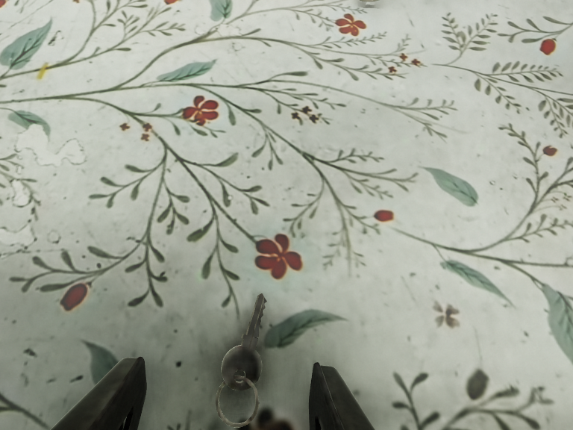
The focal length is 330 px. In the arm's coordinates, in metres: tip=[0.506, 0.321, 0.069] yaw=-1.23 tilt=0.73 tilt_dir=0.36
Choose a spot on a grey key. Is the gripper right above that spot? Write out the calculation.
Grey key: pixel (236, 356)
Where the gripper would land: (233, 372)
Offset right in the image ≈ 0.001 m
Offset up in the image ≈ 0.005 m
Image right, in the arm's axes = (cos(yaw), sin(yaw)) = (cos(-1.23), sin(-1.23)) = (0.334, -0.942)
Image up, in the arm's axes = (-sin(yaw), cos(yaw)) = (0.942, 0.334)
Move = offset right × image right + offset up × image up = 0.001 × (0.334, -0.942) + 0.005 × (0.942, 0.334) = (0.005, 0.001) m
New position = tip + move = (0.506, 0.321) + (0.005, 0.001) = (0.511, 0.322) m
Distance to move = √(0.005² + 0.001²) = 0.005 m
Lined up (within 0.02 m)? 0.005 < 0.02, so yes
